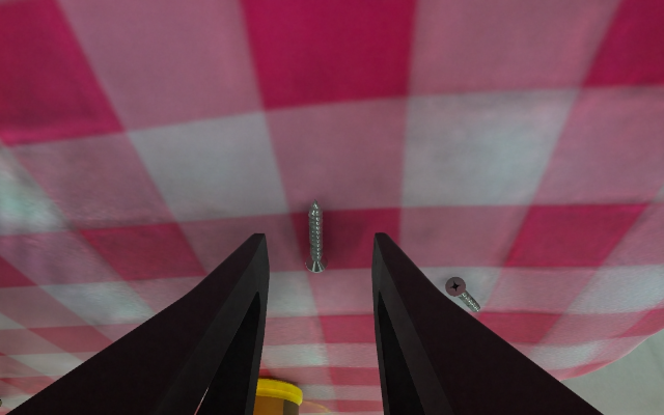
* **the silver screw at x=315, y=212 distance from viewpoint:** 10 cm.
* **pixel x=602, y=7 distance from viewpoint:** 7 cm.
* **pixel x=334, y=404 distance from viewpoint:** 27 cm.
* **pixel x=311, y=122 distance from viewpoint:** 8 cm.
* **pixel x=270, y=399 distance from viewpoint:** 21 cm.
